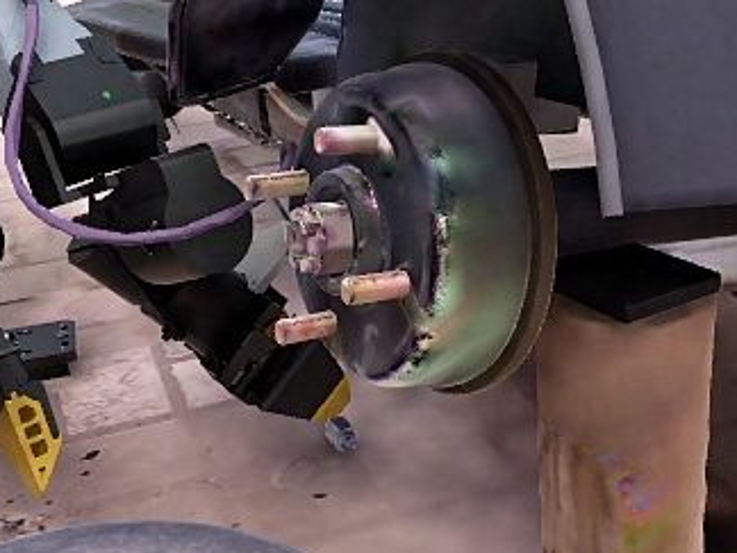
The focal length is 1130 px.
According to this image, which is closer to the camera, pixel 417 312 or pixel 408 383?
pixel 417 312

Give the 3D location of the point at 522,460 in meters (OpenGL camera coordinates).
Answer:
(0.108, -0.130, -0.800)

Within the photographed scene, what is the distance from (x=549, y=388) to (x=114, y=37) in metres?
0.495

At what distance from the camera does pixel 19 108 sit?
2.069 ft

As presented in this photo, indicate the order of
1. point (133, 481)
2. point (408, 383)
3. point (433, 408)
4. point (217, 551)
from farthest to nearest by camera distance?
1. point (433, 408)
2. point (133, 481)
3. point (217, 551)
4. point (408, 383)

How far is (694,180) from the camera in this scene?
306mm

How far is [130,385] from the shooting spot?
3.099 feet

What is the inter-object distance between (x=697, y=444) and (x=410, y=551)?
0.223 m

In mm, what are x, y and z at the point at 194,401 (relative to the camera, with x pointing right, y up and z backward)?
(-141, -102, -912)

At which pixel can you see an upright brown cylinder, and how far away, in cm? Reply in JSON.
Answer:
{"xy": [601, 490], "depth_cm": 56.1}

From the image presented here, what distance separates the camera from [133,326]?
1053 millimetres

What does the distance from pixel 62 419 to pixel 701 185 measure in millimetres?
695

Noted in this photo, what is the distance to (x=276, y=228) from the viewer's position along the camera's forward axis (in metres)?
0.745

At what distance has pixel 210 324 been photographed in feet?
2.291

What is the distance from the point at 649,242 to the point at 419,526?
257mm

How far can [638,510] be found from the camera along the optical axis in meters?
0.561

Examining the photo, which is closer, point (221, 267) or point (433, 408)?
point (221, 267)

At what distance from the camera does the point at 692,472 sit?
22.24 inches
